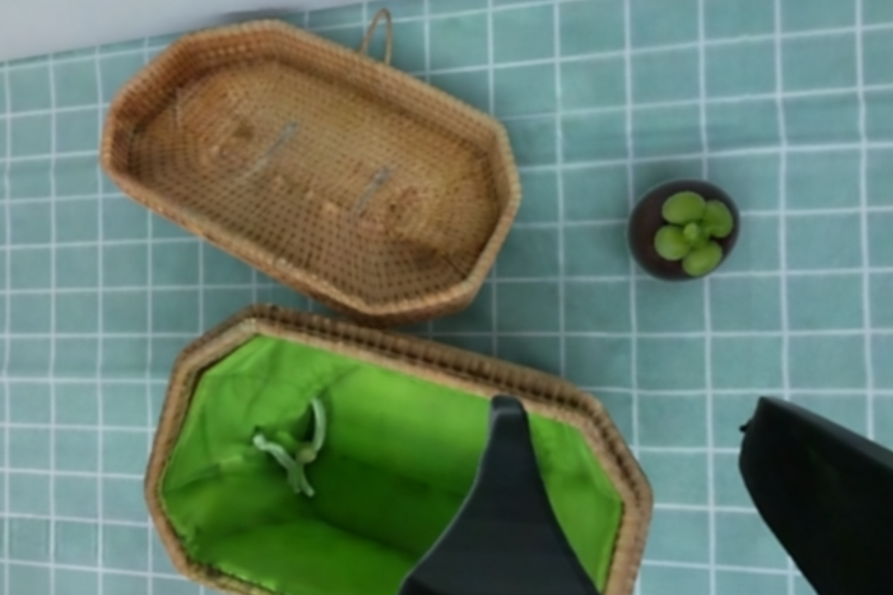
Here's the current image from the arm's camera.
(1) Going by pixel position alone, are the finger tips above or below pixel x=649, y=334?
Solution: below
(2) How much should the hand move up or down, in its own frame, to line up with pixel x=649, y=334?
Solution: down: 3.1 in
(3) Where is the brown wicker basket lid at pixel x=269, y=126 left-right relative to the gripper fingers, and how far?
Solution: left: 6.5 in
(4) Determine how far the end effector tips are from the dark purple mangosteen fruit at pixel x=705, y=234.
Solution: 8.6 in
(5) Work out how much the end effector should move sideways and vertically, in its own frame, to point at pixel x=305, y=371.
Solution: left: 5.2 in, then down: 3.9 in
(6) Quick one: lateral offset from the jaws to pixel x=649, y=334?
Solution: right: 4.0 in
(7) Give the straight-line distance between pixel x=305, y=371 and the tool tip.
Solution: 10.2 in
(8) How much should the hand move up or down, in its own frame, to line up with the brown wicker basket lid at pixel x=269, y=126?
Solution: up: 2.0 in
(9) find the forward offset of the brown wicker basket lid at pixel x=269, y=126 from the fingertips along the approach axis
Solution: 11.3 in
